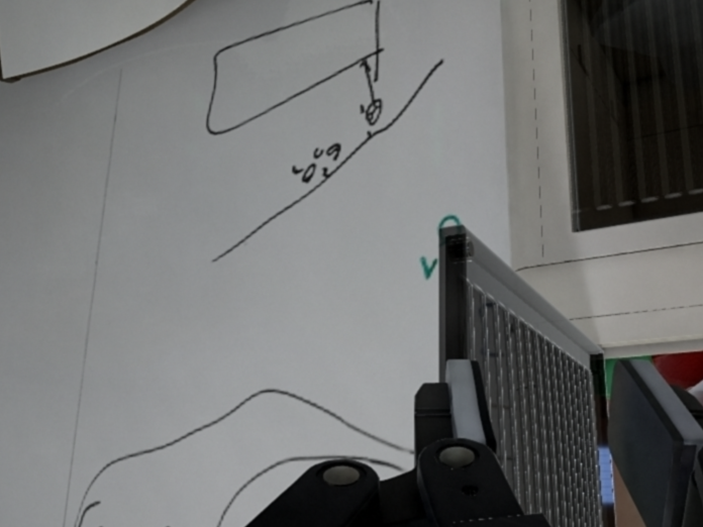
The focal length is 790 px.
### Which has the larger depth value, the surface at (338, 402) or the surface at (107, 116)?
surface at (107, 116)

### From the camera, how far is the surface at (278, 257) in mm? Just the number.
912

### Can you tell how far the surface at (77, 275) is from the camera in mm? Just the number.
1093

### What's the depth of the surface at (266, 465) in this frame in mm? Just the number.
844

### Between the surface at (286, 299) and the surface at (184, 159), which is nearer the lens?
surface at (286, 299)

